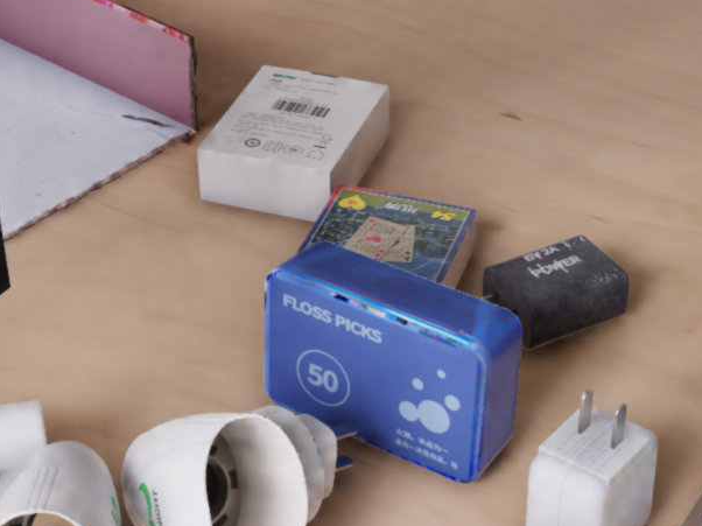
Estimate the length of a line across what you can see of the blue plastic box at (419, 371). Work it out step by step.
Actual size ≈ 9.6 cm
Edges: (264, 313), (516, 408)
Apparent size = √((516 − 264)² + (408 − 313)²) = 269 px
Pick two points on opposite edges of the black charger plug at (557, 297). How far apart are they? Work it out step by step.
Actual size ≈ 3.7 cm
Edges: (539, 248), (571, 334)
Apparent size = √((571 − 539)² + (334 − 248)²) = 92 px
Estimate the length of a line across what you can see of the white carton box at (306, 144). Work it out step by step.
Actual size ≈ 7.1 cm
Edges: (214, 126), (374, 158)
Apparent size = √((374 − 214)² + (158 − 126)²) = 163 px
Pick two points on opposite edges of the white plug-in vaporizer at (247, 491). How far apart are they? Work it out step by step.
Actual size ≈ 6.6 cm
Edges: (123, 460), (318, 509)
Apparent size = √((318 − 123)² + (509 − 460)²) = 201 px
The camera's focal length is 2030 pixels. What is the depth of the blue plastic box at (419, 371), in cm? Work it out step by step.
Depth = focal length × actual size / apparent size = 2030 × 9.6 / 269 = 72.4 cm
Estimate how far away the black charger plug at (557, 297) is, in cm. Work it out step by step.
Depth = focal length × actual size / apparent size = 2030 × 3.7 / 92 = 81.6 cm
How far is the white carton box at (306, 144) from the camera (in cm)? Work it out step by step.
Depth = focal length × actual size / apparent size = 2030 × 7.1 / 163 = 88.4 cm
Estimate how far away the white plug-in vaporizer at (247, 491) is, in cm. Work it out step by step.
Depth = focal length × actual size / apparent size = 2030 × 6.6 / 201 = 66.7 cm
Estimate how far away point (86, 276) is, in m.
0.810
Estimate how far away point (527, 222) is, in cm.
84.7
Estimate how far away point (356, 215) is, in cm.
81.5
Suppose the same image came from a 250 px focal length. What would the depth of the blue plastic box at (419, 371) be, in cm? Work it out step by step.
Depth = focal length × actual size / apparent size = 250 × 9.6 / 269 = 8.9 cm
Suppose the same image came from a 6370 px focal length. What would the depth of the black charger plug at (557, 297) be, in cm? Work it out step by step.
Depth = focal length × actual size / apparent size = 6370 × 3.7 / 92 = 256.2 cm
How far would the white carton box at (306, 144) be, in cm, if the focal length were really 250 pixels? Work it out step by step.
Depth = focal length × actual size / apparent size = 250 × 7.1 / 163 = 10.9 cm
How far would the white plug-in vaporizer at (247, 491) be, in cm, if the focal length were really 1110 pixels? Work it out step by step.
Depth = focal length × actual size / apparent size = 1110 × 6.6 / 201 = 36.4 cm
